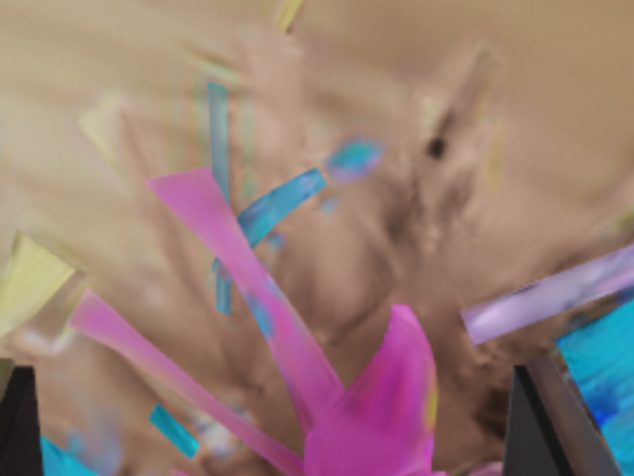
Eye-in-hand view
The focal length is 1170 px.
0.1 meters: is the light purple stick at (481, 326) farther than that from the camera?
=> Yes.
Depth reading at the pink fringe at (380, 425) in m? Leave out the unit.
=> 0.189
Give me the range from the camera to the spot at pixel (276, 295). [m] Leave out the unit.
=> 0.188
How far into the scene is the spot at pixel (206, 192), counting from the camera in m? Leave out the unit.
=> 0.184
